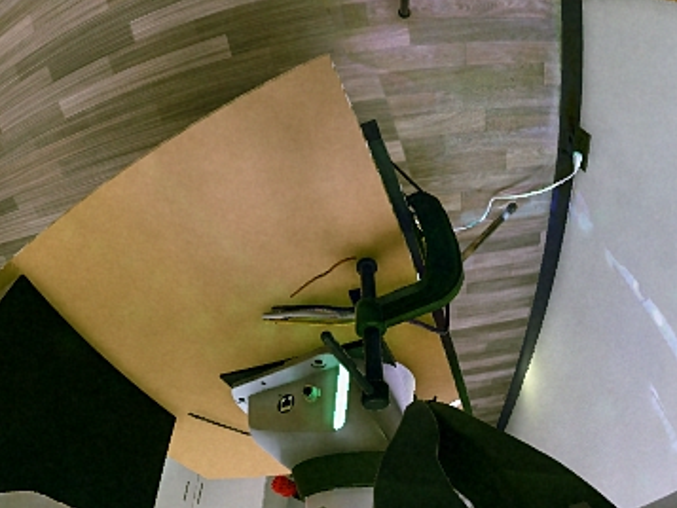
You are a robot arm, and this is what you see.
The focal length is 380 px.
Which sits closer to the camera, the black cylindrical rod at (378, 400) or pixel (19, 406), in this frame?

The black cylindrical rod at (378, 400)

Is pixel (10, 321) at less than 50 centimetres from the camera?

Yes

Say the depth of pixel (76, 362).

Approximately 36.6 centimetres

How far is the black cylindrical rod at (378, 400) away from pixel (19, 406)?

Approximately 36.7 centimetres

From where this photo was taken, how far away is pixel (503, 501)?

Approximately 7.0 centimetres

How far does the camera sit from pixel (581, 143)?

Approximately 87.7 centimetres

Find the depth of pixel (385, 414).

Approximately 35.1 centimetres

